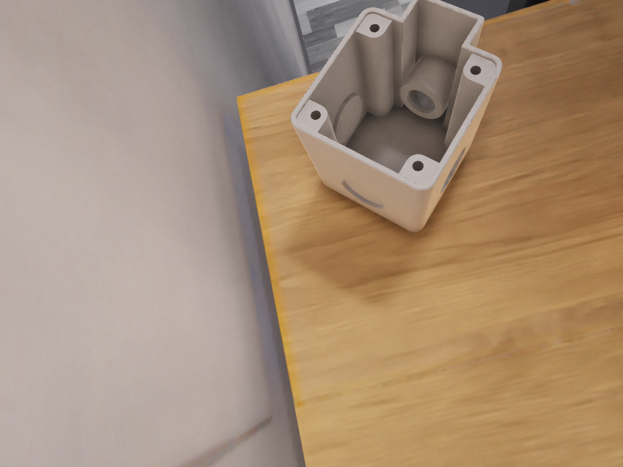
Estimate the junction box's real width, not how big it looks in the image.
[A] 62mm [B] 31mm
A
